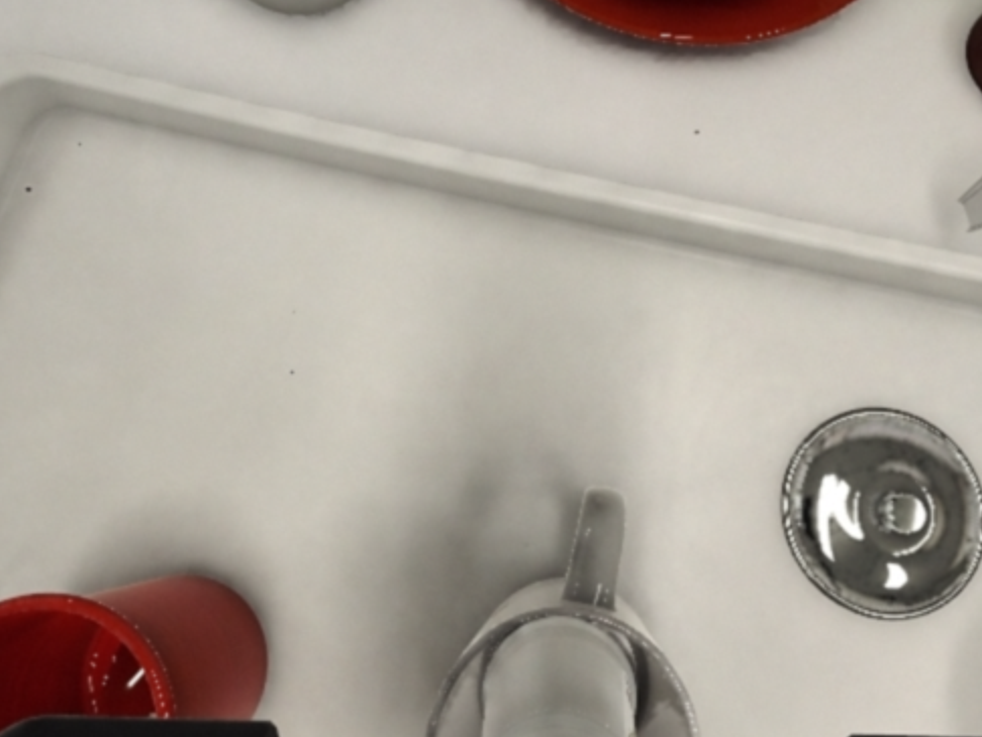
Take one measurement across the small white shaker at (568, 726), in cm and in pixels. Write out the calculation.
Real size ~ 3.7 cm
Edge pixels: (483, 726), (633, 726)
Size in the image = 633 - 483 = 150 px
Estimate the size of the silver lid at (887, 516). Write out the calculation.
Real size ~ 9.5 cm
Edge pixels: (807, 436), (961, 590)
Size in the image = sqrt((961 - 807)**2 + (590 - 436)**2) = 218 px
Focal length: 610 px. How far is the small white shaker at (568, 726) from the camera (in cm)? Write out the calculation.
Depth = focal length * real size / size in the image = 610 * 3.7 / 150 = 15.0 cm
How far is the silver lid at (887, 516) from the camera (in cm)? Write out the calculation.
Depth = focal length * real size / size in the image = 610 * 9.5 / 218 = 26.6 cm
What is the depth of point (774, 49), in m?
0.335
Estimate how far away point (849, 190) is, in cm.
32.0
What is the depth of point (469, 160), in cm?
28.8
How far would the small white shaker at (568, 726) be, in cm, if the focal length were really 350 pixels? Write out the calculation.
Depth = focal length * real size / size in the image = 350 * 3.7 / 150 = 8.6 cm
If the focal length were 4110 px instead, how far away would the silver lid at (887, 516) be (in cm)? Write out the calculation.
Depth = focal length * real size / size in the image = 4110 * 9.5 / 218 = 179.1 cm
